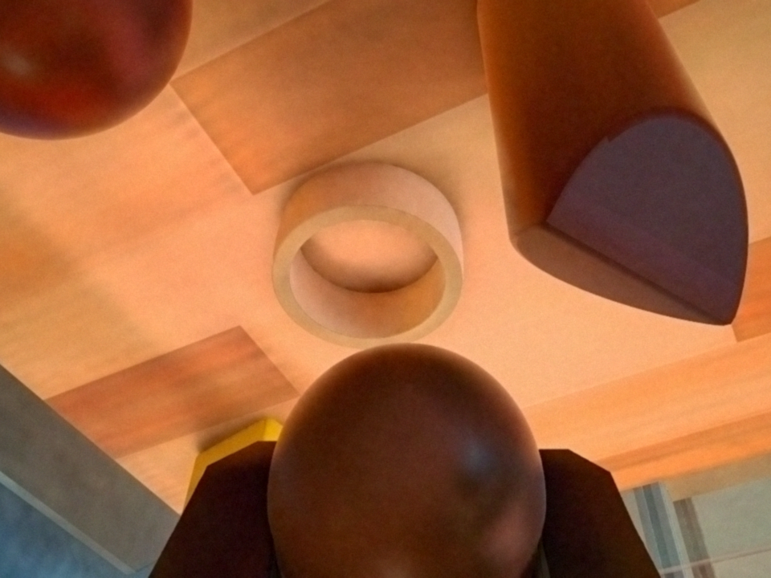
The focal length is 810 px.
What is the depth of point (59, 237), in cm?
18.0
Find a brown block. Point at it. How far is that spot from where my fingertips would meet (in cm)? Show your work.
Where the fingertips would meet: pixel (406, 471), depth: about 12.8 cm
Brown block: pixel (597, 88), depth: about 9.2 cm
Ahead = object depth - fingertip depth = 9.2 - 12.8 = -3.6 cm
Right of the fingertips: about 2.2 cm
Down from the fingertips: about -5.2 cm
Distance = sqrt(ahead^2 + right^2 + down^2) = sqrt((-3.6)^2 + 2.2^2 + (-5.2)^2) = 6.7 cm
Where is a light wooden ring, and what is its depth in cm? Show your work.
Position in the image: (414, 200)
Edges: (273, 256), (463, 256)
Apparent size = 463 - 273 = 190 px
Physical size: about 3.8 cm
Depth = focal length * physical size / apparent size = 810 * 3.8 / 190 = 16.2 cm
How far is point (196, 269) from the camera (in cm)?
18.6
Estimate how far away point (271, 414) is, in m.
0.220
